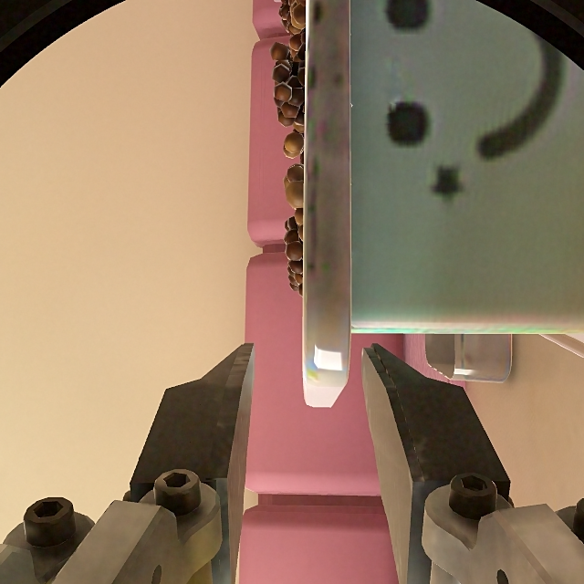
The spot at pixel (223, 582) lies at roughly 9.0 cm from the camera.
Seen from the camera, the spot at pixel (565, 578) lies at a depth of 5.7 cm.
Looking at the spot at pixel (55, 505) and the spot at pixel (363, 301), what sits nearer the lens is the spot at pixel (55, 505).
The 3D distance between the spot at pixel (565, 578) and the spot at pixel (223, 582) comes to 4.9 cm.
